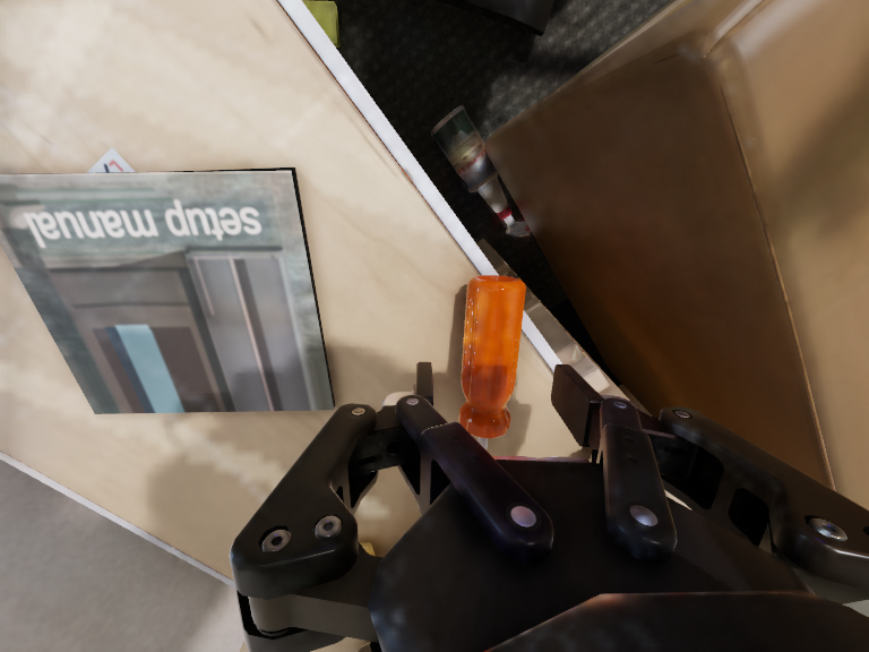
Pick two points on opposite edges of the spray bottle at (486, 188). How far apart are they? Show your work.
Actual size ≈ 29.4 cm
Endpoints: (445, 116), (513, 236)
Apparent size = √((513 − 445)² + (236 − 116)²) = 138 px
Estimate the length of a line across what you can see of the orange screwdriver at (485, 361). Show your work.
Actual size ≈ 2.9 cm
Endpoints: (462, 359), (516, 365)
Apparent size = √((516 − 462)² + (365 − 359)²) = 54 px
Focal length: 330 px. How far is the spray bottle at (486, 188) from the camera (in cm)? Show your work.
Depth = focal length × actual size / apparent size = 330 × 29.4 / 138 = 70.3 cm
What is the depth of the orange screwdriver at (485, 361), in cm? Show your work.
Depth = focal length × actual size / apparent size = 330 × 2.9 / 54 = 17.7 cm
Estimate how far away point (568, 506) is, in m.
0.076
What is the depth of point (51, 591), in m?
0.281
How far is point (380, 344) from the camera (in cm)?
19.8
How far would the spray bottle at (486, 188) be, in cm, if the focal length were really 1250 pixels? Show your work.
Depth = focal length × actual size / apparent size = 1250 × 29.4 / 138 = 266.3 cm
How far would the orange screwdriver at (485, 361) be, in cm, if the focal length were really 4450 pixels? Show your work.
Depth = focal length × actual size / apparent size = 4450 × 2.9 / 54 = 239.0 cm
